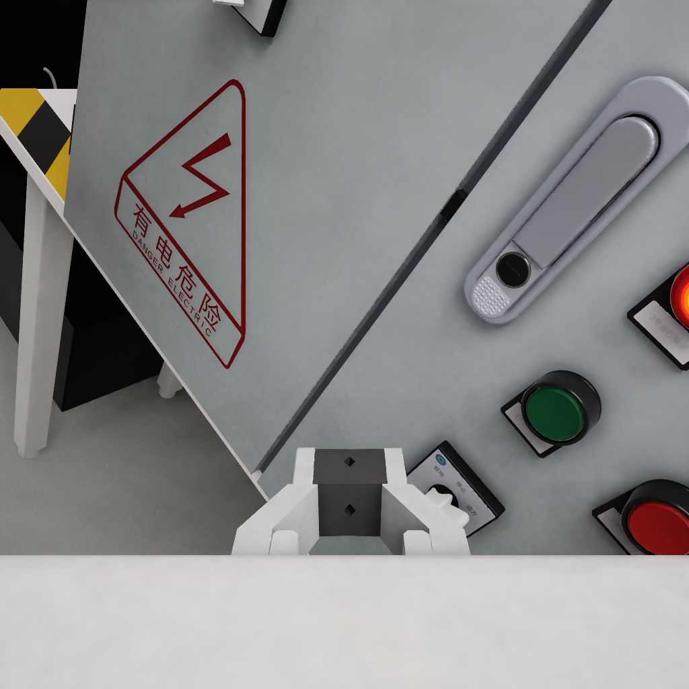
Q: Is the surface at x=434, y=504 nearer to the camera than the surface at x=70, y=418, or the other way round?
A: The surface at x=434, y=504.
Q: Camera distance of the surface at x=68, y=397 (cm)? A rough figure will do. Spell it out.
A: One hundred twenty-two centimetres.
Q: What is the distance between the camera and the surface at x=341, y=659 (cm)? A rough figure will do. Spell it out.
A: Nine centimetres.
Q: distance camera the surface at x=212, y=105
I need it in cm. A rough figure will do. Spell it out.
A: Thirty-six centimetres.
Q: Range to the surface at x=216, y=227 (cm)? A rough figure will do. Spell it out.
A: Forty centimetres.
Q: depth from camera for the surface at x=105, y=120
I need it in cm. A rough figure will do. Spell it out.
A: Forty-five centimetres.
